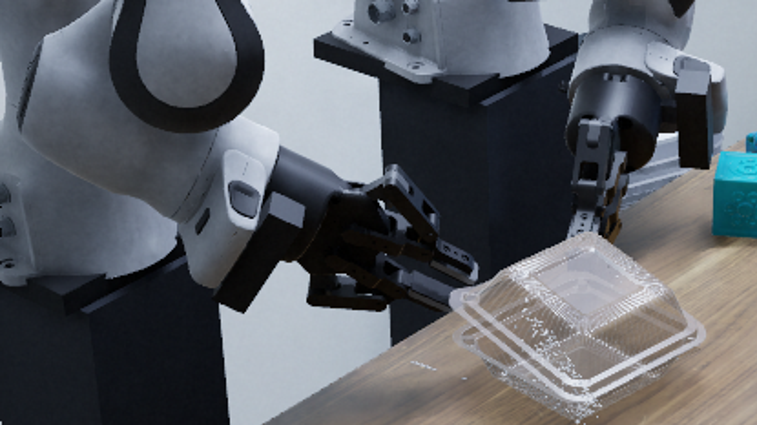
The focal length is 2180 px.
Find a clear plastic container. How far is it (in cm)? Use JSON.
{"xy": [595, 296], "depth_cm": 158.3}
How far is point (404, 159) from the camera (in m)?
2.184
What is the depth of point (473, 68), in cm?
209.1
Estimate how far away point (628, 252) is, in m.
1.811
